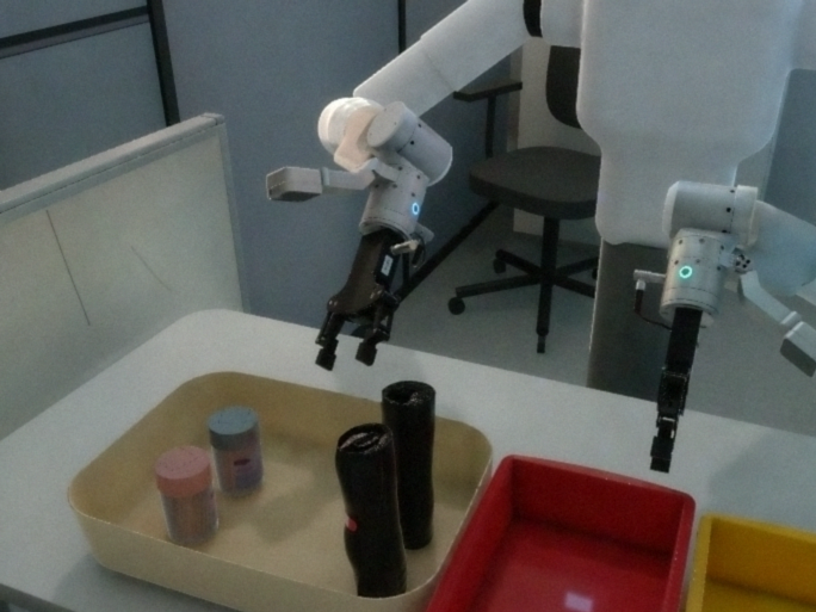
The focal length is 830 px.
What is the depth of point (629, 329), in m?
1.262
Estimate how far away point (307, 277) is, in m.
2.244
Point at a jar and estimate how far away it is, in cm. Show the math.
Location: (190, 523)
Edge pixels: (165, 520), (216, 509)
Apparent span = √((216 − 165)² + (520 − 509)²) = 52 px
Physical span ≈ 4.6 cm
Distance = focal length × physical span / apparent span = 830 × 4.6 / 52 = 73.4 cm
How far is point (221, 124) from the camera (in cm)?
120.7
